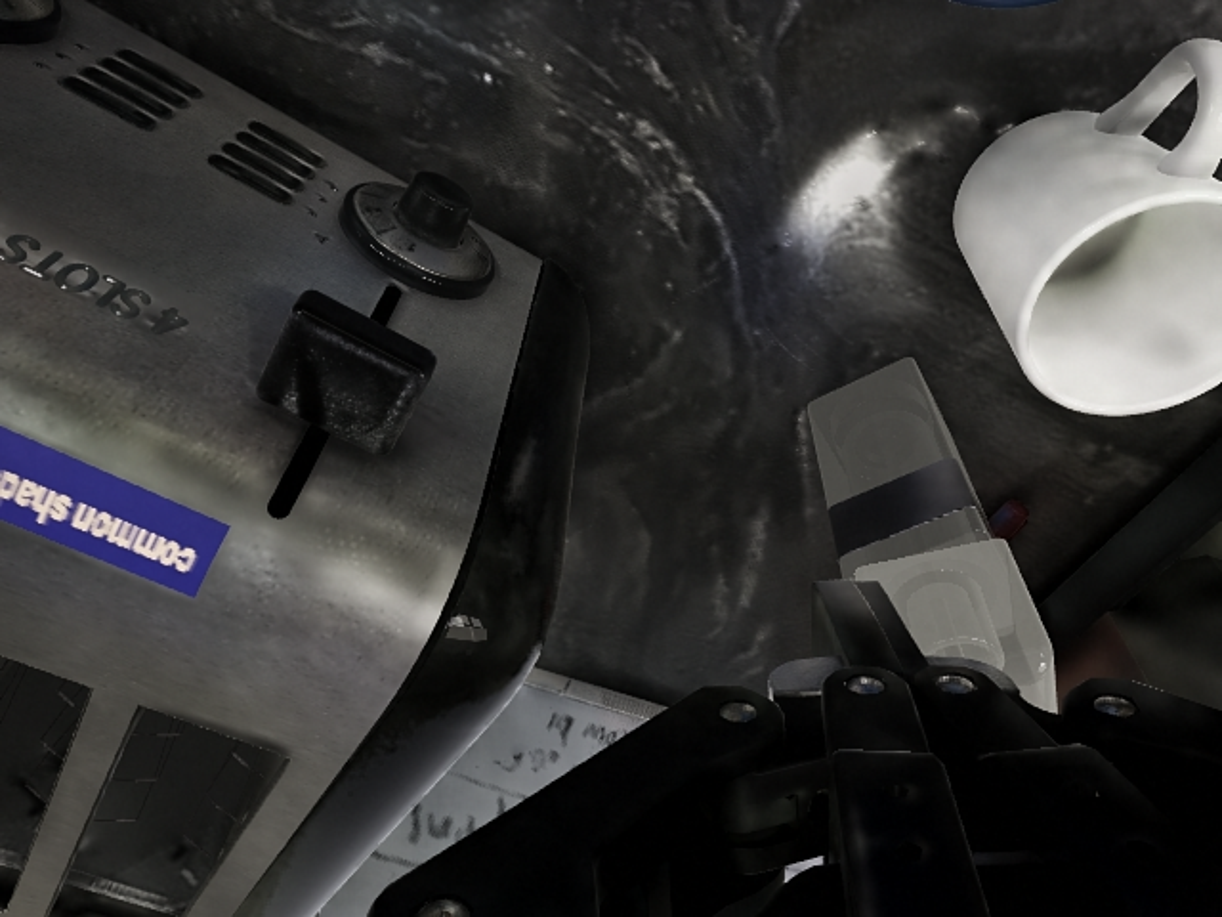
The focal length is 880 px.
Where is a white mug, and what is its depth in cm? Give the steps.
Location: (1083, 310)
Opposite edges: (1087, 110), (1087, 412)
Apparent size = 412 − 110 = 302 px
Actual size ≈ 10.0 cm
Depth = focal length × actual size / apparent size = 880 × 10.0 / 302 = 29.1 cm
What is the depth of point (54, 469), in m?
0.17
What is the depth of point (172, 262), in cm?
21.3
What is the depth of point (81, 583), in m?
0.18
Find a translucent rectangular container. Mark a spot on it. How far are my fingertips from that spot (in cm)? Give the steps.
Where the fingertips would meet: pixel (843, 628), depth ≈ 16.6 cm
Translucent rectangular container: pixel (879, 486), depth ≈ 30.6 cm
Forward = object depth − fingertip depth = 30.6 − 16.6 = 14.0 cm
Right of the fingertips ≈ 4.9 cm
Down from the fingertips ≈ -2.2 cm
Straight-line distance = √(forward² + right² + down²) = √(14.0² + 4.9² + (-2.2)²) = 15.0 cm
